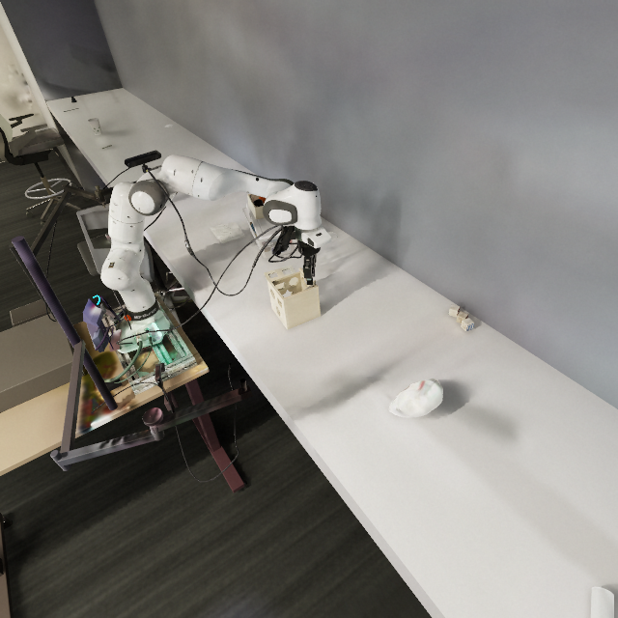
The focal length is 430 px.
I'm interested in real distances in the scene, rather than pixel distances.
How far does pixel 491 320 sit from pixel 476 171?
51.0 centimetres

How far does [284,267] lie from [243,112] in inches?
43.98

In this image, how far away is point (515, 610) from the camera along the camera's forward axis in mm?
881

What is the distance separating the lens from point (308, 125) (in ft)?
6.301

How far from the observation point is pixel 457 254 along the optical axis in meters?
1.485

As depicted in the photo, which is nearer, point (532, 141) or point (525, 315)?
point (532, 141)

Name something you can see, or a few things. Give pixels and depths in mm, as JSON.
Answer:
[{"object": "flat white square", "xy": [224, 231], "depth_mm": 2129}, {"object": "white cylinder", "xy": [600, 598], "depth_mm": 855}, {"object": "cube shaped wooden shape sorter", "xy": [303, 308], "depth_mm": 1543}, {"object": "crumpled white bag", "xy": [426, 401], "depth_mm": 1157}]

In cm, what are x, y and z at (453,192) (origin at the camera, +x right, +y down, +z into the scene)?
(46.7, -37.6, 138.4)

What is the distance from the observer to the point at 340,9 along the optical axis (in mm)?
1461

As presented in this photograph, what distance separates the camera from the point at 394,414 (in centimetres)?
125.8

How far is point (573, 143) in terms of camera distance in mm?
1015

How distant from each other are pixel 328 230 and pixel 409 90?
81.0 cm

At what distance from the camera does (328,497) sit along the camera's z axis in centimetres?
215.7

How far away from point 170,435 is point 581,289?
2.204 metres

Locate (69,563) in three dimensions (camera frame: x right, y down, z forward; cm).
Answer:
(-113.3, 120.2, 201.9)

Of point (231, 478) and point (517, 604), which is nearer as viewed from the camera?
point (517, 604)

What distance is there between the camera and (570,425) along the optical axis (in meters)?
1.188

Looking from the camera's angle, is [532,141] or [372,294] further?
[372,294]
